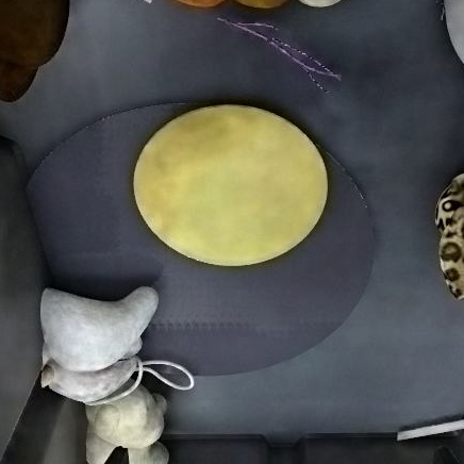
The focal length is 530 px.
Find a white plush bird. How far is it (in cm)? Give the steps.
Pixel: (87, 351)
Edge pixels: (42, 346), (141, 345)
Apparent size = sqrt((141 - 42)^2 + (346 - 345)^2) = 99 px
Physical size: about 4.1 cm
Depth = focal length * physical size / apparent size = 530 * 4.1 / 99 = 21.9 cm
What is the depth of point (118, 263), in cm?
22.8
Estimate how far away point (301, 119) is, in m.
0.189
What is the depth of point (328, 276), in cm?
23.7
